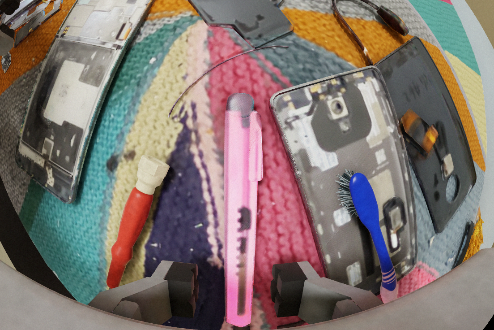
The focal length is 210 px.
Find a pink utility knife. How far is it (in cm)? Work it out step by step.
Pixel: (236, 194)
Edge pixels: (224, 220), (256, 220)
Apparent span = 256 - 224 = 32 px
Physical span ≈ 1.6 cm
Distance = focal length × physical span / apparent span = 210 × 1.6 / 32 = 10.5 cm
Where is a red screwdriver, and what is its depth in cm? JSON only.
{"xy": [156, 173], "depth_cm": 9.9}
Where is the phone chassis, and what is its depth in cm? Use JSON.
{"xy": [82, 92], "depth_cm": 11.0}
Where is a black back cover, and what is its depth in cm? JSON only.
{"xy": [415, 80], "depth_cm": 11.6}
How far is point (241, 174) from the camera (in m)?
0.105
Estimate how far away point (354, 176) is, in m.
0.094
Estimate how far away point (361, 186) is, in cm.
9.3
